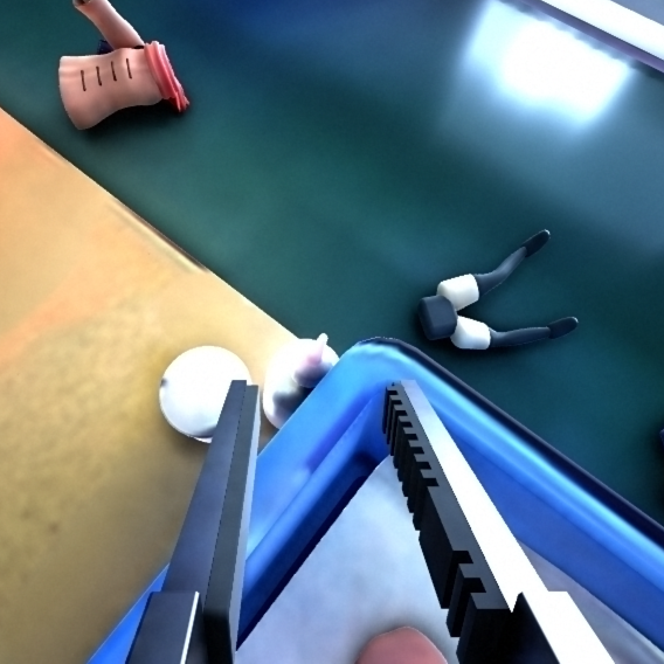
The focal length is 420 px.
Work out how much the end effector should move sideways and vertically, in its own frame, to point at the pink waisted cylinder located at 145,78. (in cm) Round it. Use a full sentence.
The sideways and vertical offset from the gripper's axis to the pink waisted cylinder located at 145,78 is 11 cm to the left and 10 cm up.
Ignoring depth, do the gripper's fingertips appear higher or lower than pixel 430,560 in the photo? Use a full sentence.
The gripper's fingertips are higher in the photo.
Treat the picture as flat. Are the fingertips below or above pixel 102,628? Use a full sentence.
The fingertips appear above pixel 102,628 in the picture.
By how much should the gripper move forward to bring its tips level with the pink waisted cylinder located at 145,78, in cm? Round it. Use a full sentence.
The fingertips would draw even with the pink waisted cylinder located at 145,78 after a forward move of 25 cm.
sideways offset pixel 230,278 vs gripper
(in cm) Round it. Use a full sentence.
To line the gripper up with pixel 230,278, it needs to move 5 cm to the left.
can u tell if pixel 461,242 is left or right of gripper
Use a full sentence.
Relative to the end effector, pixel 461,242 falls on the right.
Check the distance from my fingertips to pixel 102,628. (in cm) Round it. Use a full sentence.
The separation between the fingertips and pixel 102,628 measures 18 cm.
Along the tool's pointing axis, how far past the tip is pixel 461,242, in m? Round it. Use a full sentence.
Ignoring sideways offset, pixel 461,242 is ahead of the fingertips along the gripper's axis by 0.20 m.
